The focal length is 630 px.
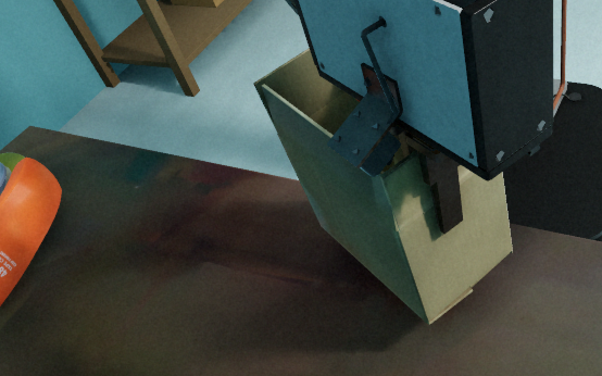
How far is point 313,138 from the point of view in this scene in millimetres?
410

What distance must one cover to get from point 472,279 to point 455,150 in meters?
0.185

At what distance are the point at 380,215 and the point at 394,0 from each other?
150mm

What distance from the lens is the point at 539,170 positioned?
116.2 cm

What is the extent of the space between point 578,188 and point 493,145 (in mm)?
940

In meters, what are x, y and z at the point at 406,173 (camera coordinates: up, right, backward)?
(0.008, 0.061, -0.349)

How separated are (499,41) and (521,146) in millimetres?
59

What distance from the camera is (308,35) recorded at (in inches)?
14.11

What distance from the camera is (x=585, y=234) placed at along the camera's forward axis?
102.1 cm

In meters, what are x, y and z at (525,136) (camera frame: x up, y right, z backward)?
(0.023, 0.102, -0.274)

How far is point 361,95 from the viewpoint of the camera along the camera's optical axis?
1.120 ft

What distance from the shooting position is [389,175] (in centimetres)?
34.3

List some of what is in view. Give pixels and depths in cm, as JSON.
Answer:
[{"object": "orange tape dispenser", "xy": [14, 207], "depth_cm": 65.1}]

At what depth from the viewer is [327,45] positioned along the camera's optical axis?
0.343 meters

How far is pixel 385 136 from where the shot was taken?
1.024 feet
